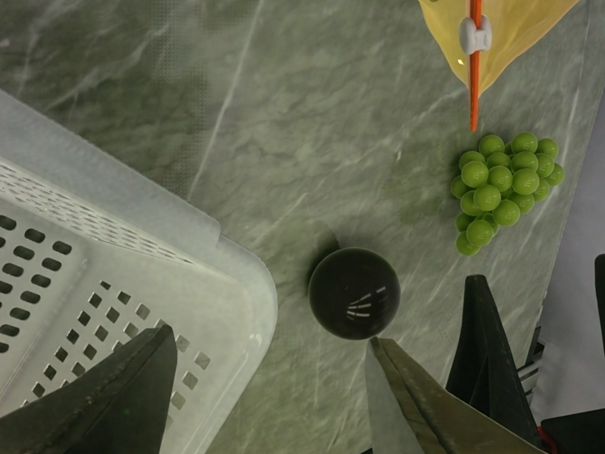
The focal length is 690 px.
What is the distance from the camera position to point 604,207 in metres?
0.690

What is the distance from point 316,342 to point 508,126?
0.765ft

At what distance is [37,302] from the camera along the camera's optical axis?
34.0 centimetres

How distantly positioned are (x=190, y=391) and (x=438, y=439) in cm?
22.8

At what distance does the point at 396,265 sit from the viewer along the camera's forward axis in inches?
20.99

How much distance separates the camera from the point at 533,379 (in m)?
0.789

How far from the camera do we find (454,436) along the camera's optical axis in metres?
0.092

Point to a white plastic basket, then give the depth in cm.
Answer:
(190, 300), 31.4 cm

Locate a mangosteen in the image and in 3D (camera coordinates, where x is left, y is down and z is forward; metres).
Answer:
(346, 282), at (-0.028, 0.035, 0.437)

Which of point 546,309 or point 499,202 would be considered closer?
point 499,202

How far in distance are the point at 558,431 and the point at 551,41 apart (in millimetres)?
342

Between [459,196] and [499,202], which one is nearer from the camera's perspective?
[499,202]

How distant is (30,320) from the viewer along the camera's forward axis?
0.340 meters

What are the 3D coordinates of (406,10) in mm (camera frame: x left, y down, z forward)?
(-66, -136, 433)

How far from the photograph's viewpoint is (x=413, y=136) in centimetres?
48.5

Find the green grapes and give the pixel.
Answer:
[512,166]

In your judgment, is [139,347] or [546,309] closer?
[139,347]

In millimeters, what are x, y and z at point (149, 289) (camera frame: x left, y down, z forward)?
(73, 30, 327)

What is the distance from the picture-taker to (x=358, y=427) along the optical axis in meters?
0.590

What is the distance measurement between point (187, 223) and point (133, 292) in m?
0.097
